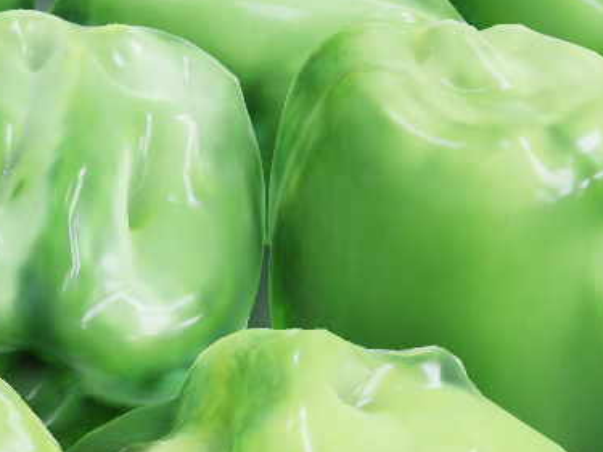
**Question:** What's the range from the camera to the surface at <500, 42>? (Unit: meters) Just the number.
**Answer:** 0.544

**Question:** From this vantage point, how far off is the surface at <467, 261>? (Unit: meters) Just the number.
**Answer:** 0.515

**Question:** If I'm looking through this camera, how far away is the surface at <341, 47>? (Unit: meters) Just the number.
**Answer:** 0.536

